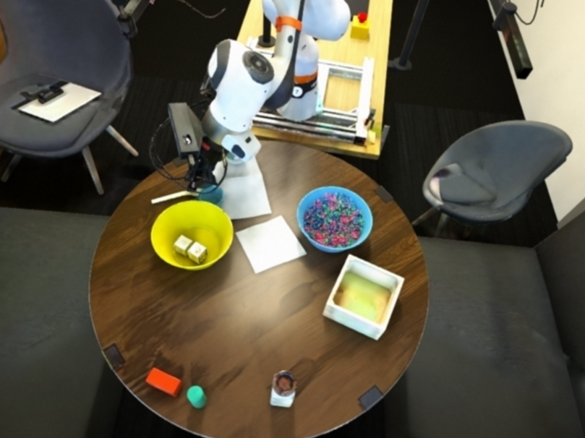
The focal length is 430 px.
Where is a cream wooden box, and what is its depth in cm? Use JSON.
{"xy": [349, 301], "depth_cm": 95.5}
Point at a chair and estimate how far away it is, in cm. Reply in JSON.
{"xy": [522, 152], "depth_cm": 173.3}
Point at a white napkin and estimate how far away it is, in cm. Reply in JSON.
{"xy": [259, 248], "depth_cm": 100.4}
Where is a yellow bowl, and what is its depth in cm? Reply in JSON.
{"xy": [200, 218], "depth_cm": 100.1}
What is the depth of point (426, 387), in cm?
154.4
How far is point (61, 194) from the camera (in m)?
2.274
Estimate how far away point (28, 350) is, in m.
1.501
